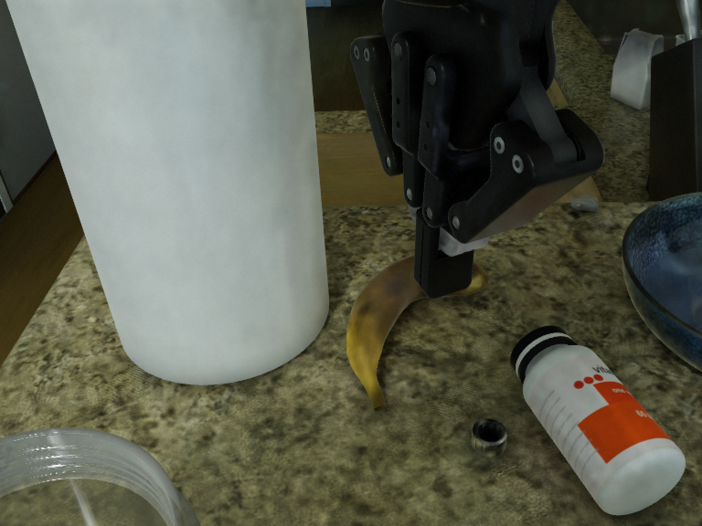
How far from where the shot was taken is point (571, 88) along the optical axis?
43.64 inches

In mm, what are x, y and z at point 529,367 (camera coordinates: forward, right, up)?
(408, 107, -63)

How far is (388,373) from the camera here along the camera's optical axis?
1.480 feet

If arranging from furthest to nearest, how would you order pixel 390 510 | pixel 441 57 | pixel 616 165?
pixel 616 165 > pixel 390 510 > pixel 441 57

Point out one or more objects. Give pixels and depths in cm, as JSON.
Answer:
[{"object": "white paper towel roll", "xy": [137, 153], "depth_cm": 34.5}, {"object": "small hollow cylinder", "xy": [491, 434], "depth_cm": 40.3}, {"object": "overripe banana", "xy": [397, 277], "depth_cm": 48.5}, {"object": "white container", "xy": [588, 398], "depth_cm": 36.3}]

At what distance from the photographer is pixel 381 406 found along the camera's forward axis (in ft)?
1.384

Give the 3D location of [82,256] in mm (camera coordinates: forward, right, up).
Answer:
(577, -227, 6)

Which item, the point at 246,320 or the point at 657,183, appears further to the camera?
the point at 657,183

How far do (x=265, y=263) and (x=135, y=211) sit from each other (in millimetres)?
81

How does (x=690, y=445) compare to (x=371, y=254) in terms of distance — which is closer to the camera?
(x=690, y=445)

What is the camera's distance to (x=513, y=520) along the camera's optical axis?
36.1 centimetres

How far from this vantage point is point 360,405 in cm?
43.0

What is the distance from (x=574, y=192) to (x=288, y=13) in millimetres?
550

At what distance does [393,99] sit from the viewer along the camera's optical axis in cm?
25.3

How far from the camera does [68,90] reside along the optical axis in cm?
33.5

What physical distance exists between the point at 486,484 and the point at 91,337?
295 millimetres

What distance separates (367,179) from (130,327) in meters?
0.442

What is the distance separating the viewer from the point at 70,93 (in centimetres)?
33.5
